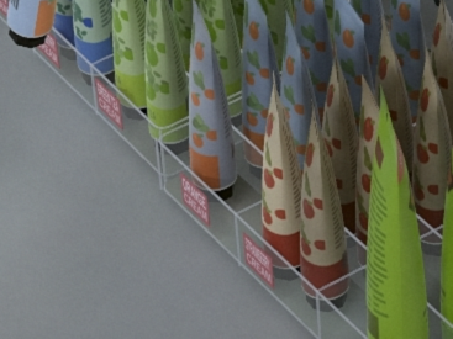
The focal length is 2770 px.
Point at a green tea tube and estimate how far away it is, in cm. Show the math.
Location: (172, 95)
Edge pixels: (144, 40), (178, 39)
Size in pixels = √((178 - 144)² + (40 - 39)²) = 34 px
Actual size ≈ 1.8 cm
Depth = focal length × actual size / size in pixels = 2770 × 1.8 / 34 = 146.6 cm
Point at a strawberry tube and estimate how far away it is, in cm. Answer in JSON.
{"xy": [327, 261], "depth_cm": 134.5}
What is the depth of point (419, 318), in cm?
130.2
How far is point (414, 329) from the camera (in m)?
1.304
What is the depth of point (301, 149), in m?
1.395
